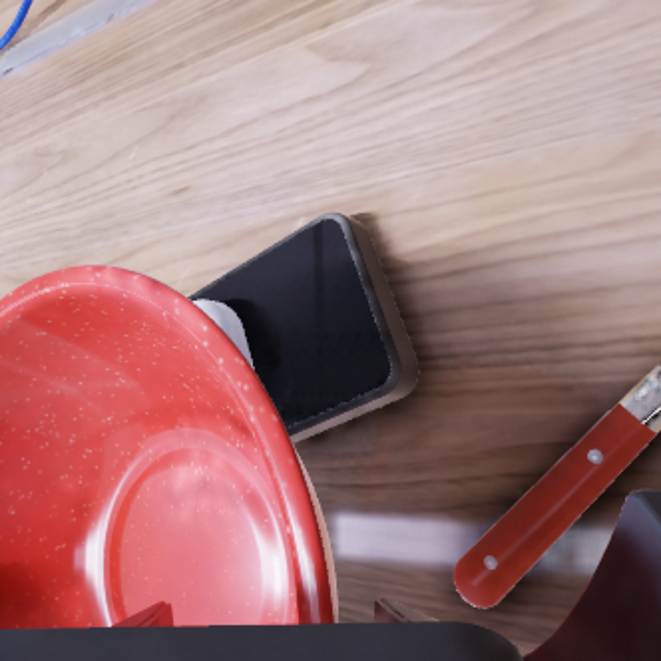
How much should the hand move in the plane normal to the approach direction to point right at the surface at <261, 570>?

2 mm left; 26 mm down.

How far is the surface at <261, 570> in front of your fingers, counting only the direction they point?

37 mm forward.

